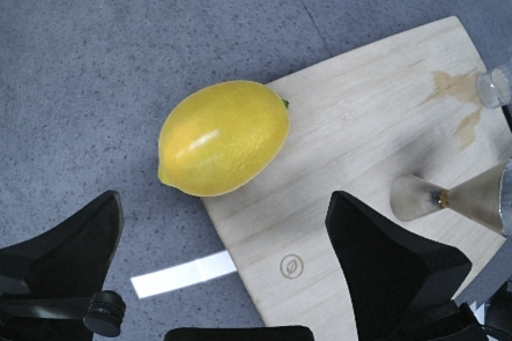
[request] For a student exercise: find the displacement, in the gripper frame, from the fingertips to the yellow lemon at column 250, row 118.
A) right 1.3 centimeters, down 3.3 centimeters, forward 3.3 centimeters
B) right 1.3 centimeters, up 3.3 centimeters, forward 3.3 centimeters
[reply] B
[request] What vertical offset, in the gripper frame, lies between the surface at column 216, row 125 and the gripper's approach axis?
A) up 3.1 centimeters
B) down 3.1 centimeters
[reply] A
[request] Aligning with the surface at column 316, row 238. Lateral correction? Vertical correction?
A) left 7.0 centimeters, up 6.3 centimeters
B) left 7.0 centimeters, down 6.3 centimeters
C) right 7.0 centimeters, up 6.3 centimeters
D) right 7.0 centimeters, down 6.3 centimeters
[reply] D
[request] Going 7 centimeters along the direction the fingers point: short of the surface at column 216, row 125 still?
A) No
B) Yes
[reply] A
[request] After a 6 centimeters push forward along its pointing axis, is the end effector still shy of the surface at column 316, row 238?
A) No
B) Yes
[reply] A
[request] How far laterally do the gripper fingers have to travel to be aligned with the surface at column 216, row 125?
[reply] left 0.4 centimeters
